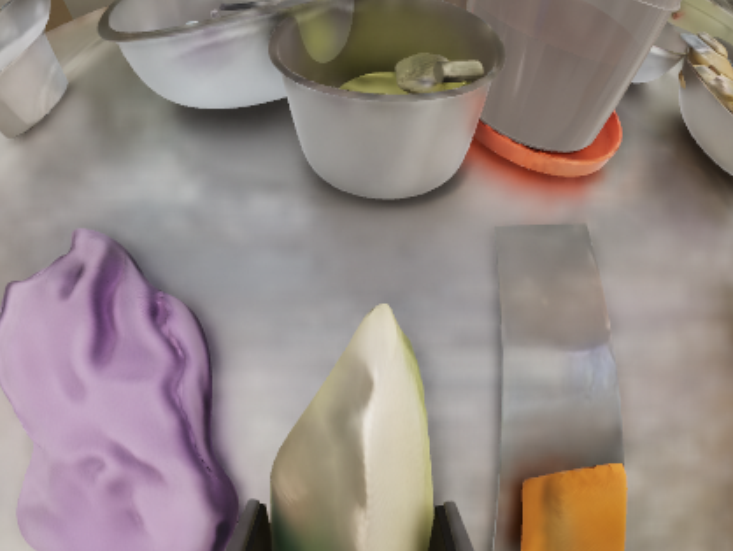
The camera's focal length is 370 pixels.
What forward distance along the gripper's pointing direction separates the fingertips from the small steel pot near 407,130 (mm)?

77 millimeters

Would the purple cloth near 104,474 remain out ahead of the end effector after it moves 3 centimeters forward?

no

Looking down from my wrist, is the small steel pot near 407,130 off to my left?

no

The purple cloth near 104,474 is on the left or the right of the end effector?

left

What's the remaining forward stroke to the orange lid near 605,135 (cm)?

16.6 centimeters

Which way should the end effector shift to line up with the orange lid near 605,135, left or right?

right

